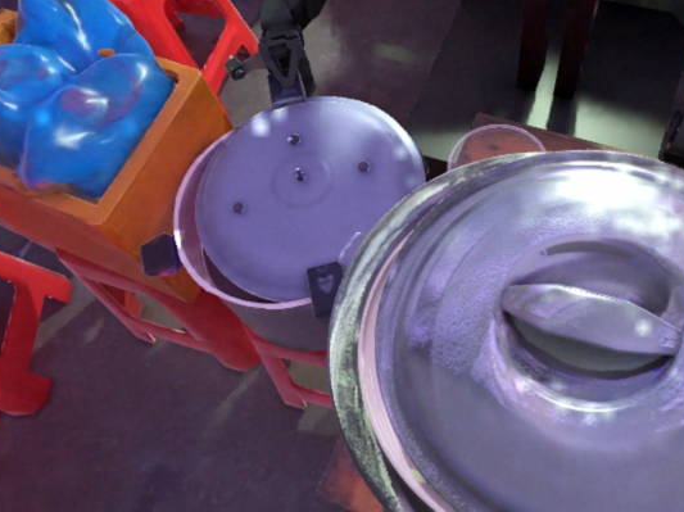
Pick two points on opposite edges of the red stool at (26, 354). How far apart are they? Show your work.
Real size ≈ 40.0 cm
Edges: (26, 262), (26, 414)
Size in pixels = 414 - 262 = 152 px
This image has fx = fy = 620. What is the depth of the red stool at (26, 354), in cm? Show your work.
Depth = focal length · real size / size in pixels = 620 · 40.0 / 152 = 163.2 cm
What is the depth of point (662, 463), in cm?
38.5
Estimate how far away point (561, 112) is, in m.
1.525
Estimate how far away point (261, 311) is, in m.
0.897
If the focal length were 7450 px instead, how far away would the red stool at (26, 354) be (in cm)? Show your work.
Depth = focal length · real size / size in pixels = 7450 · 40.0 / 152 = 1960.5 cm
